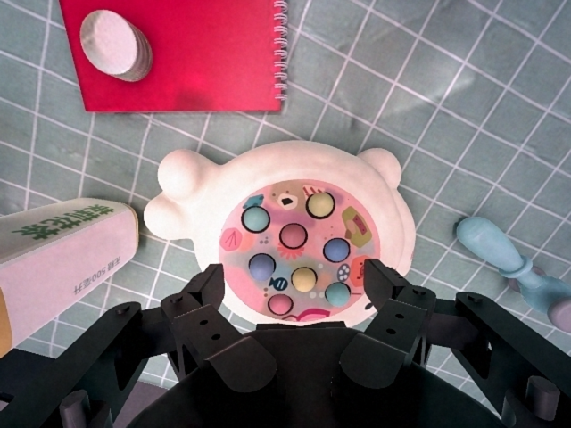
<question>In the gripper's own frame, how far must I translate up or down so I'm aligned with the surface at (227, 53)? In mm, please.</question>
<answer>Up by 158 millimeters</answer>
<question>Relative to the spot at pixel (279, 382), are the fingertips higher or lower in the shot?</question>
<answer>Higher</answer>
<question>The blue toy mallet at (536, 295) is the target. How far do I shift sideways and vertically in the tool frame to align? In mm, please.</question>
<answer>Right by 240 millimeters; down by 56 millimeters</answer>
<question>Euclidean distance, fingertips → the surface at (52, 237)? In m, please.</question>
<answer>0.157 meters</answer>
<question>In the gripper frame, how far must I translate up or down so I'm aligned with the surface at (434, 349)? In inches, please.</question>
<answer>Down by 6.6 inches</answer>
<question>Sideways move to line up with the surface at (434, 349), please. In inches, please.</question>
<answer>Right by 7.5 inches</answer>
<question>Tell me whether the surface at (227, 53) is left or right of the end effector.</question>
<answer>Left</answer>
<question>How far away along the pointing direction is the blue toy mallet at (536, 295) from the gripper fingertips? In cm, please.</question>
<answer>6.9 centimeters</answer>
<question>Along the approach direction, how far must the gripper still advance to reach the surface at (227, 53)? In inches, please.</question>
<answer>2.8 inches</answer>
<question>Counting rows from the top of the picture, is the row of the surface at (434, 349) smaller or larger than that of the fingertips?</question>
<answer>Larger</answer>
